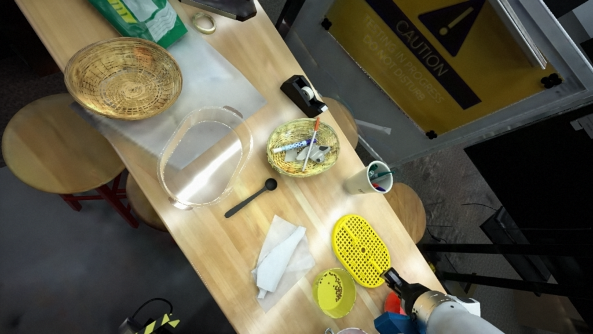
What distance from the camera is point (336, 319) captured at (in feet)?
2.272

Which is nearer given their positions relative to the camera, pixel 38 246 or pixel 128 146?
pixel 128 146

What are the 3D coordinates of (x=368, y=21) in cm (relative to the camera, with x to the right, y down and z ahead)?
(34.9, -70.8, 125.4)

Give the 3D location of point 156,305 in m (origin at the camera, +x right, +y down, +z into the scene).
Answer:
(-0.703, 0.694, 1.291)

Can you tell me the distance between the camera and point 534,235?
1.454m

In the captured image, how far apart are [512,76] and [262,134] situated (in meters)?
1.084

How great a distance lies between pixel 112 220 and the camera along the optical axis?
1.307m

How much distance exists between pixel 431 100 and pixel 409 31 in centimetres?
36.8

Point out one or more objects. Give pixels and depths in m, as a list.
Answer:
- yellow green bowl [346,304]: 0.687 m
- white napkins [284,261]: 0.662 m
- light yellow basket [300,124]: 0.760 m
- yellow strainer insert [342,220]: 0.765 m
- brown wicker basket [178,80]: 0.629 m
- black tape dispenser [293,89]: 0.776 m

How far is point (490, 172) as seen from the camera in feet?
4.707

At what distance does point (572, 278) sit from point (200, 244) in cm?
200.1

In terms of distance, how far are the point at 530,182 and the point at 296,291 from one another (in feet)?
4.552

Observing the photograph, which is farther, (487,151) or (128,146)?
(487,151)

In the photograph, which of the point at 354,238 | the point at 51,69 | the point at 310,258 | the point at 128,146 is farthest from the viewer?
the point at 51,69

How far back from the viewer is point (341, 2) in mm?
1262

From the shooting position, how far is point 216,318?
4.545ft

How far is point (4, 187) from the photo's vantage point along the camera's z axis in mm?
1173

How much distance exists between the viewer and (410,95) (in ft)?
4.552
